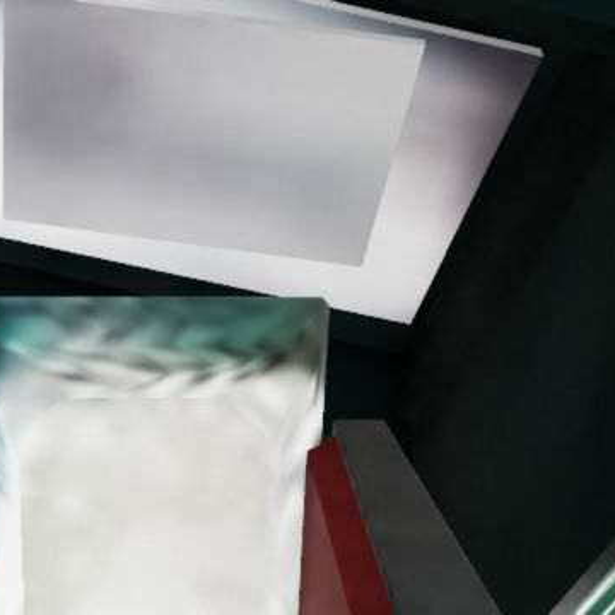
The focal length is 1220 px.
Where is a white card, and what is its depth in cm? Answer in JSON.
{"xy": [91, 137], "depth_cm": 18.1}
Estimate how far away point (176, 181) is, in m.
0.185
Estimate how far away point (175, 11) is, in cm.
16.5
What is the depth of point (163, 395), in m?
0.105
